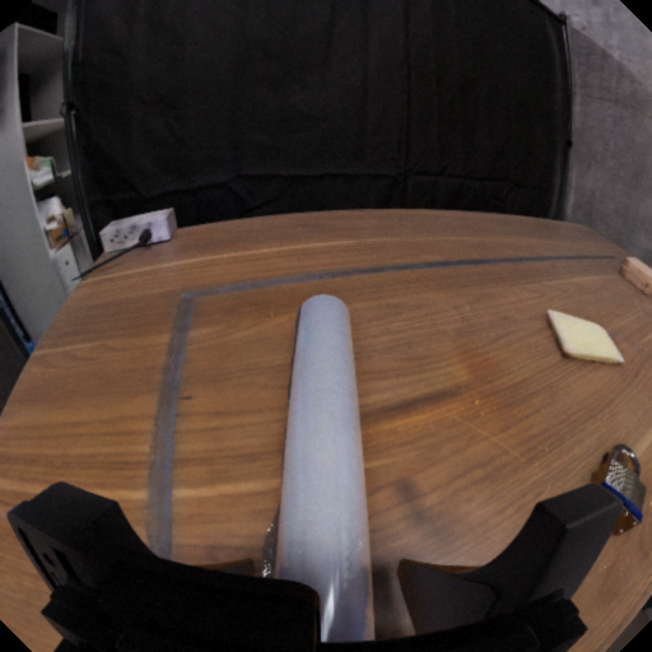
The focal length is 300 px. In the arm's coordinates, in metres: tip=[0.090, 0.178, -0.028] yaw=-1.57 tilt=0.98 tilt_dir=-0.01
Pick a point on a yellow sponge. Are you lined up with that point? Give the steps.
Yellow sponge: at (588, 338)
Where the gripper would land if lowered straight down: (325, 570)
Error right in the picture ~ 0.317 m
Error up in the picture ~ 0.186 m
Picture right, in the arm's axes = (cos(yaw), sin(yaw)) = (cos(-1.57), sin(-1.57)) = (0.001, -1.000)
Picture up, in the arm's axes = (-sin(yaw), cos(yaw)) = (1.000, 0.001)
Move = error right * picture right + error up * picture up = 0.317 * (0.001, -1.000) + 0.186 * (1.000, 0.001) = (0.186, -0.317) m
Goal = tip + move = (0.090, 0.178) + (0.186, -0.317) = (0.276, -0.139) m
Distance to move = sqrt(0.186**2 + (-0.317)**2) = 0.368 m
Lined up (within 0.02 m)? 0.368 >= 0.02, so no
